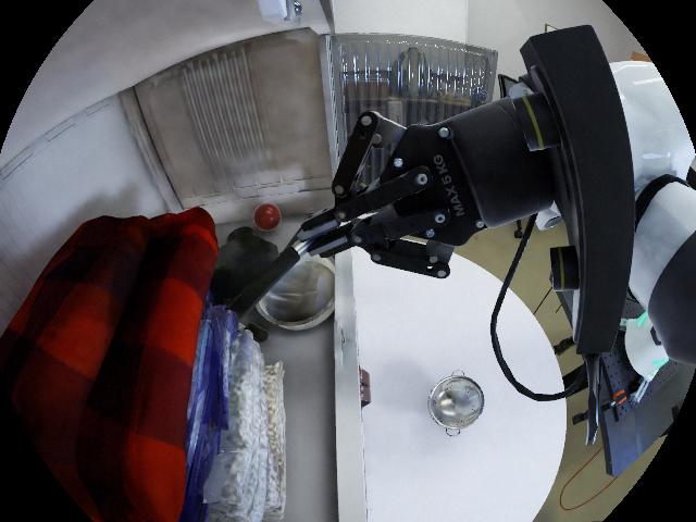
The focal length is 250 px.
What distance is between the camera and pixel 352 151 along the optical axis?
0.140 metres

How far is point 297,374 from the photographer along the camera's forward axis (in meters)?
0.208

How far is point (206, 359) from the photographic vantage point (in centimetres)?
11.3

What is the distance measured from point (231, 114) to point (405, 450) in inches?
23.14

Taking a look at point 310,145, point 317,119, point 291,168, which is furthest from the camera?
point 291,168

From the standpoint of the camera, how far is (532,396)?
12.1cm

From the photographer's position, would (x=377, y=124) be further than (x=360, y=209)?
No

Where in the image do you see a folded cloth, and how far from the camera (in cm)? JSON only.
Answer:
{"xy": [259, 419], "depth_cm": 13.4}

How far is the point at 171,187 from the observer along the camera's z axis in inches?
12.60

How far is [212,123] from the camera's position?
258mm

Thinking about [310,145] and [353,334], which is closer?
[353,334]

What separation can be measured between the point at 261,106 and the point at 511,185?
282mm

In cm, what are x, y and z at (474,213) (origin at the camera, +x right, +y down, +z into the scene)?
(7.9, -3.0, 14.1)

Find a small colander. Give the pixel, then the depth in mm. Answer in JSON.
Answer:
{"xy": [455, 400], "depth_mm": 384}

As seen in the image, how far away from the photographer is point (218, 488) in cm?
8.0

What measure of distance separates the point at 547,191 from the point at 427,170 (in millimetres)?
69

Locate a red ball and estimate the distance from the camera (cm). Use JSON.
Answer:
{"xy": [271, 219], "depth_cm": 32.1}

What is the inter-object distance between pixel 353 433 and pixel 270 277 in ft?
0.415

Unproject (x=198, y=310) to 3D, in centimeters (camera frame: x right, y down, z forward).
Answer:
(-8.2, 2.7, 11.9)

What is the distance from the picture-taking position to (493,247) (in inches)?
64.90
